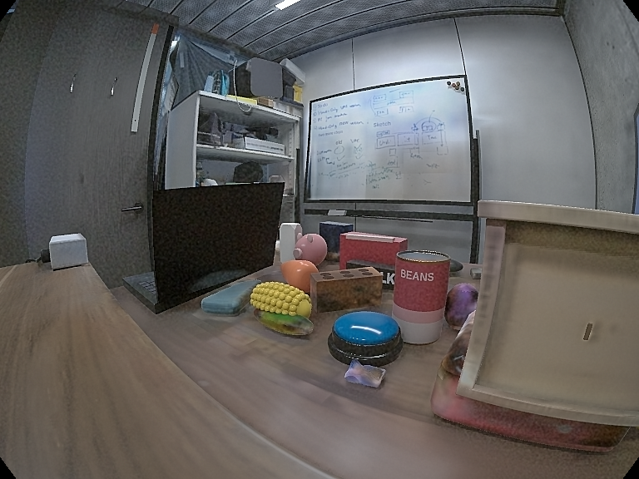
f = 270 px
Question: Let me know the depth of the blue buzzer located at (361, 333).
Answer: 0.257 m

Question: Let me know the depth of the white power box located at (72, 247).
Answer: 0.303 m

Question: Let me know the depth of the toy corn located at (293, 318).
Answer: 0.314 m

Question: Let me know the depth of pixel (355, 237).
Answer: 0.556 m

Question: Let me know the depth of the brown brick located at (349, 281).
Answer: 0.395 m

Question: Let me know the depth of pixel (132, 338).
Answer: 0.144 m

